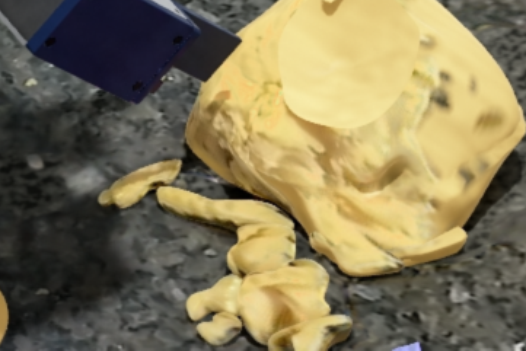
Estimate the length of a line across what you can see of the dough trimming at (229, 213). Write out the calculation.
Physical span: about 6.4 cm
Edges: (160, 202), (294, 224)
Apparent span = sqrt((294 - 160)^2 + (224 - 202)^2) = 136 px
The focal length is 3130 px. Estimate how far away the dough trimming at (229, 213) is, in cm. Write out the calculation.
Depth = focal length * physical span / apparent span = 3130 * 6.4 / 136 = 147.3 cm
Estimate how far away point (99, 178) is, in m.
1.51
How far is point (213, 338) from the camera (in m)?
1.43
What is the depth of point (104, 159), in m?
1.52
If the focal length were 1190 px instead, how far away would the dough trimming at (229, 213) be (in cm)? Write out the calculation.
Depth = focal length * physical span / apparent span = 1190 * 6.4 / 136 = 56.0 cm
